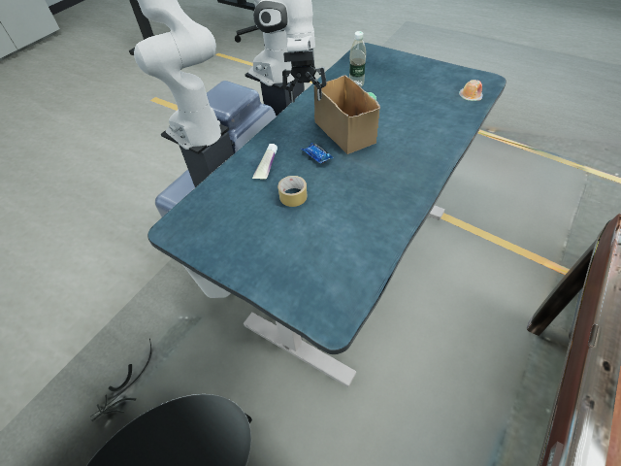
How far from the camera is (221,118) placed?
5.245ft

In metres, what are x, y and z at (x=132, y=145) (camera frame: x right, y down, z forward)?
(-1.212, -0.598, 2.741)

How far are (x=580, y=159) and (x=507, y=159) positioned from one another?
0.428 metres

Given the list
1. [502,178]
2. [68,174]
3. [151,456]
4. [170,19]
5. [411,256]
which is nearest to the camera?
[151,456]

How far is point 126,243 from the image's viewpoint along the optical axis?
220.2 centimetres

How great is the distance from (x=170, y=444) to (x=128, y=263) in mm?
1207

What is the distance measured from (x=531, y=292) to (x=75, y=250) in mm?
2341

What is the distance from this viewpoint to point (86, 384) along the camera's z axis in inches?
67.74

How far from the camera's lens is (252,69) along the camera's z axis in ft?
5.996

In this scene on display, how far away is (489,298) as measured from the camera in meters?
1.888

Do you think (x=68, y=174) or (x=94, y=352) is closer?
(x=94, y=352)

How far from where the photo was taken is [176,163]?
2599 mm

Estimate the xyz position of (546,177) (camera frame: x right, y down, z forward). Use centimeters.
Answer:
(138.8, -32.8, 236.6)

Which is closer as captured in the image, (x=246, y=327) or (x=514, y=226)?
(x=246, y=327)

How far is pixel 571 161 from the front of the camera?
7.997 feet

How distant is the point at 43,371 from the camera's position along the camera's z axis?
1.768 metres

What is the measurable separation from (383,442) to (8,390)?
158.6 cm
